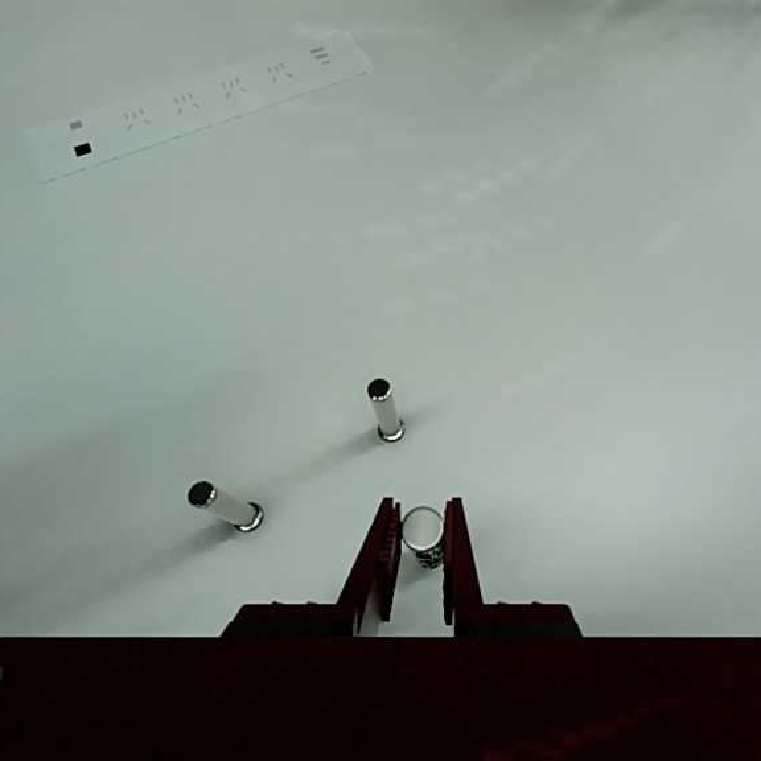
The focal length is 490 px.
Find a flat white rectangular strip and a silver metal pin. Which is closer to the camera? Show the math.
Flat white rectangular strip: pixel (111, 135), depth ~ 40.2 cm
Silver metal pin: pixel (423, 533), depth ~ 18.1 cm
Depths: 18.1 < 40.2
Answer: silver metal pin
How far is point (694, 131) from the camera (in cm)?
40.8
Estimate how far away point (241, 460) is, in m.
0.286
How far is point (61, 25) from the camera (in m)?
0.474
